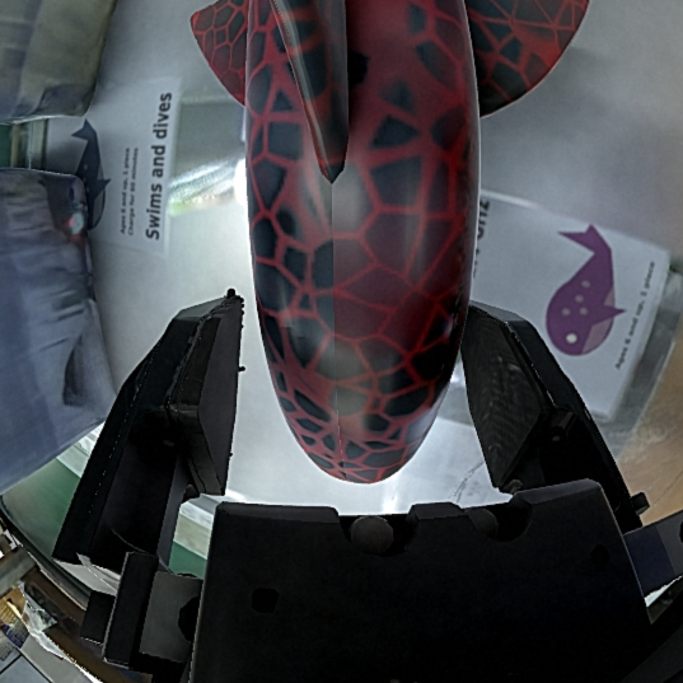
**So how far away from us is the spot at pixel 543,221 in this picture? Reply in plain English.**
Somewhere near 140 mm.

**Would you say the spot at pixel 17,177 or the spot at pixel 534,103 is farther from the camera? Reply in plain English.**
Probably the spot at pixel 17,177.

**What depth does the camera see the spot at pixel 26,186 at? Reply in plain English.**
Approximately 157 mm.

